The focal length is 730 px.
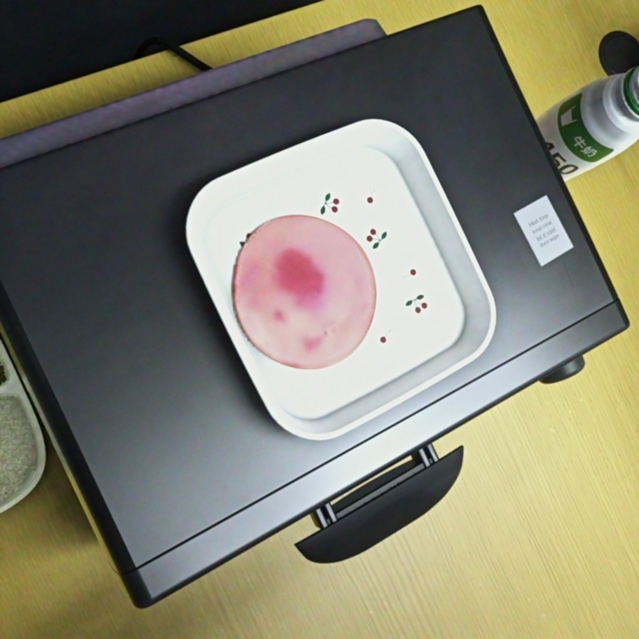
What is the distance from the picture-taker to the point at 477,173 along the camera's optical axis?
446 mm

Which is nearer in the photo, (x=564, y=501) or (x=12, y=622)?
(x=12, y=622)

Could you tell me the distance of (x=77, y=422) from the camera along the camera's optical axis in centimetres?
35.8

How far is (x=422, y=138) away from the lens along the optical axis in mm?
437

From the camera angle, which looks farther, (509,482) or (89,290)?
(509,482)

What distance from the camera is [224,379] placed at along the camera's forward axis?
1.257 ft

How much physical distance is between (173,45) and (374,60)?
23.3cm

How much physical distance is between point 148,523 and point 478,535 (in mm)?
358

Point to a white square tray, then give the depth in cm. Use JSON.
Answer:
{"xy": [363, 186], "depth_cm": 41.7}

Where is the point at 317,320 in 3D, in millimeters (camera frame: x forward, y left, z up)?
(396, 1, -1)

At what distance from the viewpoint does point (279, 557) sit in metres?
0.58

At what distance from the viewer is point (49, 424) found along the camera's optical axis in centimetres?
35.9

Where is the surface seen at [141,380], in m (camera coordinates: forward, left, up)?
(0.370, 0.090, -0.031)

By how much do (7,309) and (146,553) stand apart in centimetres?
13.8

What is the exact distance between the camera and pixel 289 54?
1.411 ft

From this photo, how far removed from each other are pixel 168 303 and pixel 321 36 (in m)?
0.19

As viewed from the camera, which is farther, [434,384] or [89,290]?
[434,384]

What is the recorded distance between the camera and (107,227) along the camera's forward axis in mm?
373

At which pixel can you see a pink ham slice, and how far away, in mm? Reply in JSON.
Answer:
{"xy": [278, 271], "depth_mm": 393}
